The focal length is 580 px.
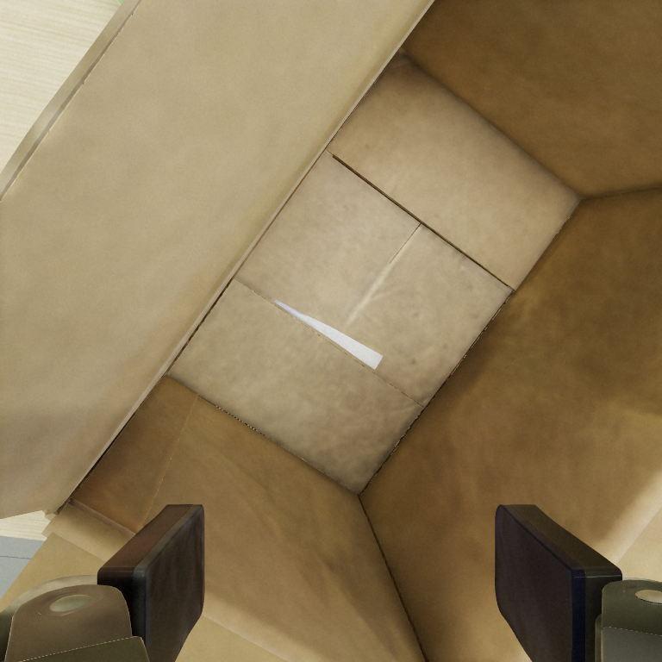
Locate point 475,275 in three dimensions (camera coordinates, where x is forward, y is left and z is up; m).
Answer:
(0.505, -0.125, 0.048)

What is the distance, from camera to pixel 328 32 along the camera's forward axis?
0.599 feet

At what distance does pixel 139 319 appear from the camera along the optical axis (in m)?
0.19

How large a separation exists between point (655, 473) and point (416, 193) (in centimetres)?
29.6

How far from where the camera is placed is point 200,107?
15.8 centimetres

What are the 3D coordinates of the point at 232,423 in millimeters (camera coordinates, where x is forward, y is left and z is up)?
(478, 81, -76)

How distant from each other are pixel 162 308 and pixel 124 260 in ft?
0.11

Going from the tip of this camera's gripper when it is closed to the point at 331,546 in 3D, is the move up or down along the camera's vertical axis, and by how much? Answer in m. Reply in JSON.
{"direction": "down", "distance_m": 0.093}

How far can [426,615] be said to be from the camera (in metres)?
0.34

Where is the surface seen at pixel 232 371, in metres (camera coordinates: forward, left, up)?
(0.488, 0.083, -0.034)

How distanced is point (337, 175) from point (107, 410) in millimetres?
320

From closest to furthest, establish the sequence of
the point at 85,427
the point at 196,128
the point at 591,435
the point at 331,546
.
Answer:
the point at 196,128 < the point at 85,427 < the point at 591,435 < the point at 331,546

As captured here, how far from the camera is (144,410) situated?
379 millimetres

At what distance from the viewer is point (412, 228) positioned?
493 millimetres

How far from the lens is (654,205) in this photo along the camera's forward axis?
0.40 m

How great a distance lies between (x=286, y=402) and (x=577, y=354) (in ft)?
0.78

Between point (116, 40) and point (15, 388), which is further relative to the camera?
point (15, 388)

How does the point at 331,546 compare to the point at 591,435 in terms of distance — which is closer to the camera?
the point at 591,435

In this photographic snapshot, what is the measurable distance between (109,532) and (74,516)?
1.5 centimetres

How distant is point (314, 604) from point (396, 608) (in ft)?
0.26

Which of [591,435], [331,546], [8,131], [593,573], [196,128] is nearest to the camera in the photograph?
[593,573]

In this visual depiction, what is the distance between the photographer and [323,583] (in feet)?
1.04

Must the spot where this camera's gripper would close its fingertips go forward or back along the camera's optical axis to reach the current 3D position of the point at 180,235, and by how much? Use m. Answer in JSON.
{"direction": "forward", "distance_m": 0.062}

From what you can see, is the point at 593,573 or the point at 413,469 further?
the point at 413,469

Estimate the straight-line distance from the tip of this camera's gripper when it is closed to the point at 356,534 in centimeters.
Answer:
31.5

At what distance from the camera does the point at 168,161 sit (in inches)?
6.32

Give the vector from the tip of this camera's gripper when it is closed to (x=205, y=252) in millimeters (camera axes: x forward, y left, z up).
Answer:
(79, 48, 72)
